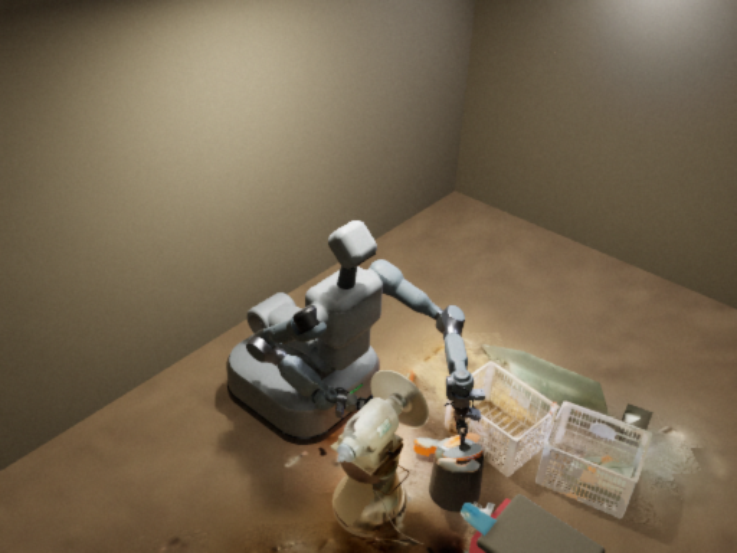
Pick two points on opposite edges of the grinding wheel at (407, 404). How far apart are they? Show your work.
Real size: about 26.7 cm
Edge pixels: (377, 372), (425, 423)
Size in the image = sqrt((425 - 377)^2 + (423 - 372)^2) = 70 px
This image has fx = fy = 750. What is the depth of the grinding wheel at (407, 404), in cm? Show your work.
Depth = focal length * real size / size in the image = 750 * 26.7 / 70 = 286.1 cm
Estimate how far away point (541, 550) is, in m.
2.705
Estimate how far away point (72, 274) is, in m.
3.056
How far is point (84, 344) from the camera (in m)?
3.252
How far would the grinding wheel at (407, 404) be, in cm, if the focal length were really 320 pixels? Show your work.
Depth = focal length * real size / size in the image = 320 * 26.7 / 70 = 122.1 cm
